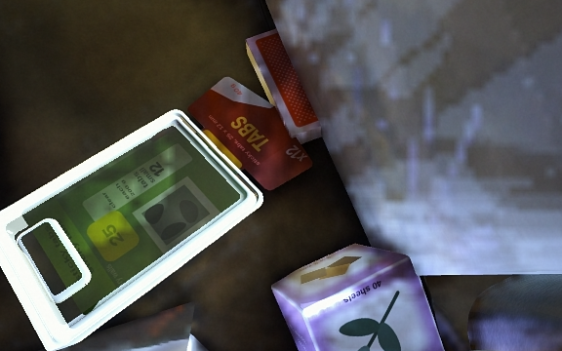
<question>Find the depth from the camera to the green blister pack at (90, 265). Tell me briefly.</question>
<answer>Close to 21.9 centimetres.</answer>
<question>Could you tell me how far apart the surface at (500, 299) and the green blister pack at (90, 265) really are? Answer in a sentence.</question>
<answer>They're about 21.5 centimetres apart.</answer>
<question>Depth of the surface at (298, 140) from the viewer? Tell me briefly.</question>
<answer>Maybe 27.5 centimetres.</answer>
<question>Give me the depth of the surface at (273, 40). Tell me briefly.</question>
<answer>About 30.7 centimetres.</answer>
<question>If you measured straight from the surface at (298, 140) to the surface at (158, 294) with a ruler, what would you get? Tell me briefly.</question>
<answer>Somewhere around 13.2 centimetres.</answer>
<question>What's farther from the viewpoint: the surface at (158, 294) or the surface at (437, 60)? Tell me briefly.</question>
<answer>The surface at (158, 294), I'd say.</answer>
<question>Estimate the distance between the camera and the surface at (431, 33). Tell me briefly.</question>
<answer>11.2 centimetres or so.</answer>
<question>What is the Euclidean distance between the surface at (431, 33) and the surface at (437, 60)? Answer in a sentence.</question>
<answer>It comes to 0.7 centimetres.</answer>
